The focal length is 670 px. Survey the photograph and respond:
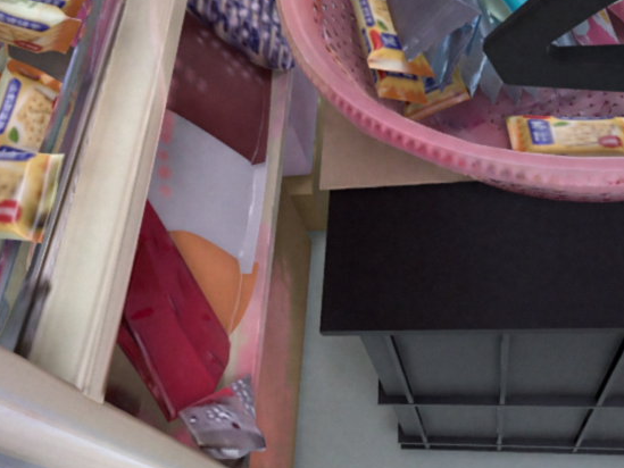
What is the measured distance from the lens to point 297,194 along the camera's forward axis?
85.8 cm

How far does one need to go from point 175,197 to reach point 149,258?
0.067 m

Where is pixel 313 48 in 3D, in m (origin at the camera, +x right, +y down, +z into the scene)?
(0.001, -0.110, 0.397)

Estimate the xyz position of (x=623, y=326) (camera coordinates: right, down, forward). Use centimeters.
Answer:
(18.9, 5.6, 41.0)

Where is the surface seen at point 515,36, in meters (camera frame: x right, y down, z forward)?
(0.049, -0.047, 0.161)

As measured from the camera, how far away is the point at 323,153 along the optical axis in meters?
0.520

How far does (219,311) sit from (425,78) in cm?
27.9

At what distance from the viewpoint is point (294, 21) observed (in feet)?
1.346

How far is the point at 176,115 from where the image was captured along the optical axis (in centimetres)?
62.5

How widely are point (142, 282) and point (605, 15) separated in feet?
1.333

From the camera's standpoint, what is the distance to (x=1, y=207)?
0.279m

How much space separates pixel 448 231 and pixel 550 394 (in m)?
0.202

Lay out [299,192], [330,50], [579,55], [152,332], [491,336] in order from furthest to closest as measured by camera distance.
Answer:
[299,192] > [152,332] > [491,336] > [330,50] > [579,55]

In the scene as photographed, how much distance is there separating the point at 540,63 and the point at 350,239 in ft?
1.056

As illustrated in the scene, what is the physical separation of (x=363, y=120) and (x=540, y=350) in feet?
0.747

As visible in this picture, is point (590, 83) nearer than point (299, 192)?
Yes

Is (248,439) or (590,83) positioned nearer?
(590,83)

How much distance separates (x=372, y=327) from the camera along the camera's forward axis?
0.446 metres

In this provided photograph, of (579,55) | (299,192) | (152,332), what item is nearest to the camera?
(579,55)

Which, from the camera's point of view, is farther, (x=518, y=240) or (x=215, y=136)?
(x=215, y=136)

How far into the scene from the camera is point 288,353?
0.786m

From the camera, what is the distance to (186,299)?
1.880ft

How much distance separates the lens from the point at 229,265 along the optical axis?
631 mm
